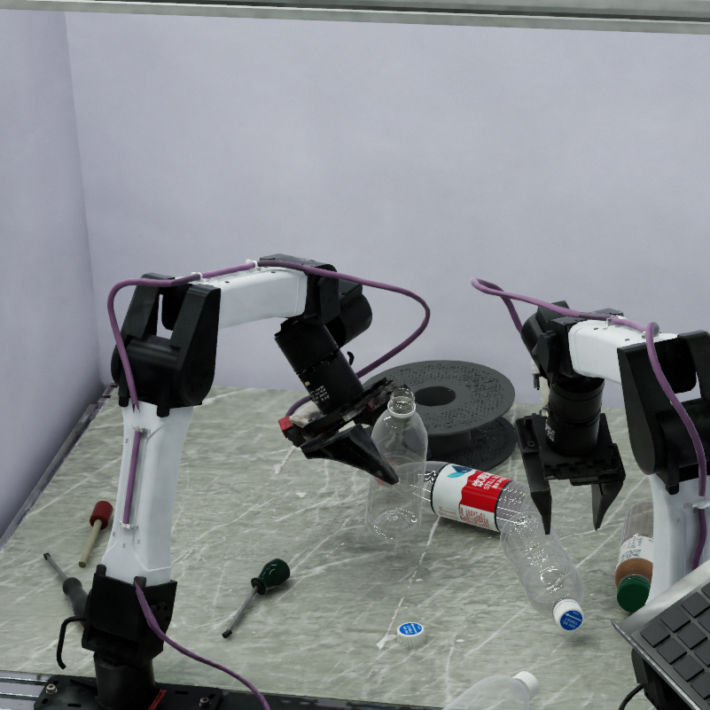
Question: In terms of distance to the camera, which is greater: the surface at [647, 473] or the surface at [206, 129]?
Answer: the surface at [206, 129]

Question: Work out how far the clear bottle @ [400, 507] is from the camera's viewpoint.
Answer: about 10.8 feet

Question: Based on this photo, what's the distance between the long screwdriver @ [280, 573] and the clear bottle @ [400, 507]?
Answer: about 0.5 feet

Question: Estimate the distance that separates the surface at [647, 473] and the surface at [159, 129].
Answer: about 3.6 feet

Question: Work out which of the surface at [612, 474] and the surface at [159, 129] is closer to the camera.
Answer: the surface at [612, 474]

Question: Estimate how far from the lens the long screwdriver @ [280, 573] is.
Answer: about 11.0 feet

Question: quick q: the surface at [303, 379] under 20 feet from the cam?
Answer: yes

Question: 20 feet — is the surface at [167, 429] closer than that to the camera?
Answer: yes

